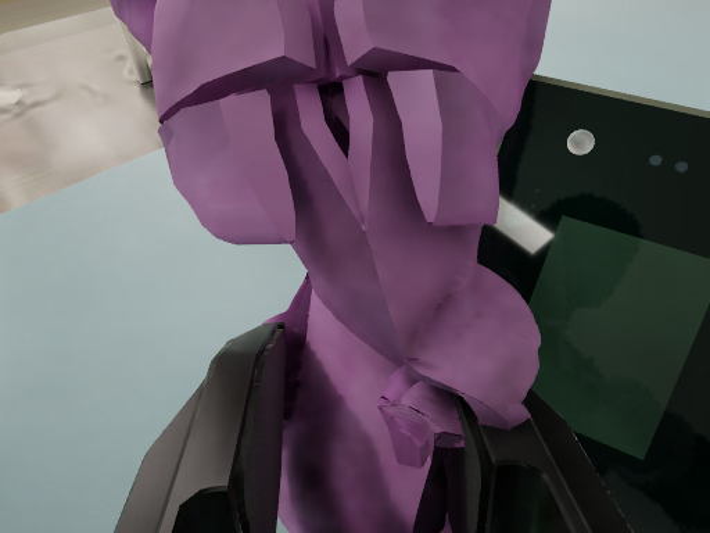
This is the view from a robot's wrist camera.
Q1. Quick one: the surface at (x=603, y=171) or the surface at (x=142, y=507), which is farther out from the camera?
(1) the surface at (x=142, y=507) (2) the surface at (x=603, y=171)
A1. 2

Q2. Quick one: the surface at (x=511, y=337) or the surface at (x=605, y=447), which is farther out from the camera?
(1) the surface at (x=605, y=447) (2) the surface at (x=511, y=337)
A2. 1

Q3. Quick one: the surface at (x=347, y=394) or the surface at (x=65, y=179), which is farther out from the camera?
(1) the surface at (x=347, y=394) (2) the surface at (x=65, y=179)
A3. 2

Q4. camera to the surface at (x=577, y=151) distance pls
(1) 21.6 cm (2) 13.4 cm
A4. 2

